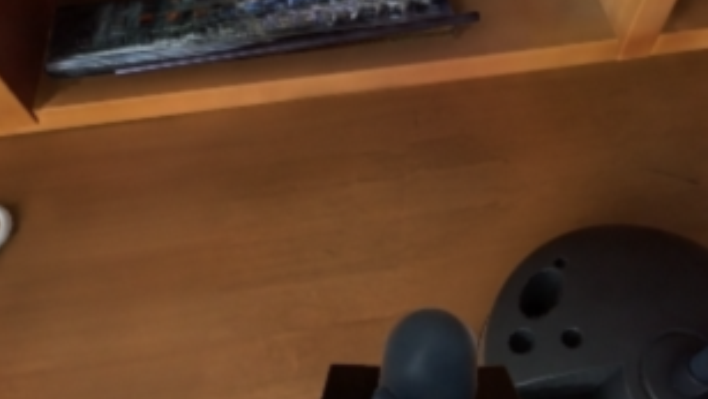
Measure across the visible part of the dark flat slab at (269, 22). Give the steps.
True size ≈ 17.6 cm
Edge pixels: (48, 45), (449, 5)
Size in pixels = √((449 - 48)² + (45 - 5)²) = 403 px
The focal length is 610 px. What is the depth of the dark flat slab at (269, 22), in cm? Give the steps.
Depth = focal length · true size / size in pixels = 610 · 17.6 / 403 = 26.6 cm
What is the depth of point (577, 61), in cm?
28.8
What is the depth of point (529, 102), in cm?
46.9
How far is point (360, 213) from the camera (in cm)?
42.0
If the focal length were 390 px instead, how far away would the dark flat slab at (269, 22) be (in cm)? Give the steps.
Depth = focal length · true size / size in pixels = 390 · 17.6 / 403 = 17.0 cm
